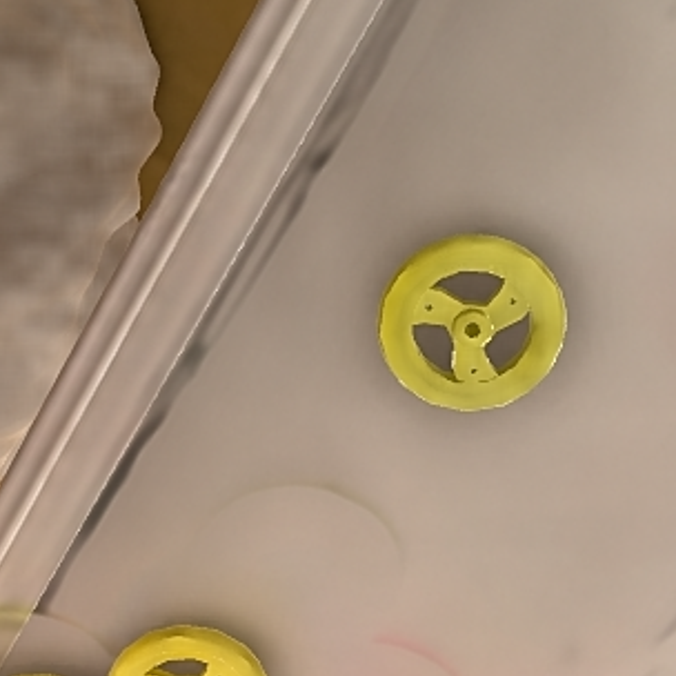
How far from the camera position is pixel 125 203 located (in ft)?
1.722

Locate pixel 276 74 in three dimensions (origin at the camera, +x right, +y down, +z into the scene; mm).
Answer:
(-9, -40, 172)

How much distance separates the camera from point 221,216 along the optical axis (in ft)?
0.593

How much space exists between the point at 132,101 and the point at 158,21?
0.283 ft

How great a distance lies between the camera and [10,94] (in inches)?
15.96

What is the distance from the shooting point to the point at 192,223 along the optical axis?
0.181m

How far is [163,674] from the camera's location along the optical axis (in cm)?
21.4

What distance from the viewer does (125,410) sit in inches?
7.67

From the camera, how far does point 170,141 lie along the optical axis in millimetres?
661

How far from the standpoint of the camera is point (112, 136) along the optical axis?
0.515 m

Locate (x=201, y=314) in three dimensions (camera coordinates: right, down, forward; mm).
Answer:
(-22, -4, 188)

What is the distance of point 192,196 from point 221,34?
19.15 inches

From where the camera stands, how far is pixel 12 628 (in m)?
0.213

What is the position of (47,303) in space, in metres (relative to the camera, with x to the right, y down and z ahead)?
(-0.116, -0.014, 0.462)
